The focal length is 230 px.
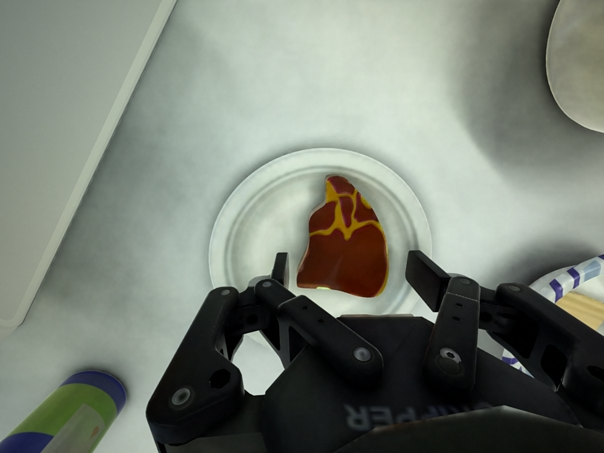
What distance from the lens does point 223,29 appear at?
136 mm

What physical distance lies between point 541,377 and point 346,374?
8.3 cm

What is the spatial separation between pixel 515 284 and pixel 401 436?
0.11 m

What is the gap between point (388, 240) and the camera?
0.17 m

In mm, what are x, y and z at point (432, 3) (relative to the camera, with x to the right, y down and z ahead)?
(78, -132, 139)

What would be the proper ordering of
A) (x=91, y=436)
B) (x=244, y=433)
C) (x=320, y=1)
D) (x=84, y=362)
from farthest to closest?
(x=84, y=362) → (x=91, y=436) → (x=320, y=1) → (x=244, y=433)

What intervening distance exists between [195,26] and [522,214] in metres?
0.26

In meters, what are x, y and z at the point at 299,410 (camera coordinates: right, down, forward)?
(-0.001, 0.047, 0.060)

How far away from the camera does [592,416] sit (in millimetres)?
63

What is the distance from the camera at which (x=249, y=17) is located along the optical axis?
0.14 m

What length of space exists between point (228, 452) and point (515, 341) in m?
0.12

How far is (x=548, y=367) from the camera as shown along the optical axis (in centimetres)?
8.8

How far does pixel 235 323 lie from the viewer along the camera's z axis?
106mm

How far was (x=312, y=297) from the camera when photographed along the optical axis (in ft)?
0.59

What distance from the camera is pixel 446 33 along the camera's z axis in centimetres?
14.3

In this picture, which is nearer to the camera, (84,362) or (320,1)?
(320,1)

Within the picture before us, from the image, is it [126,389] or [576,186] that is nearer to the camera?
[576,186]
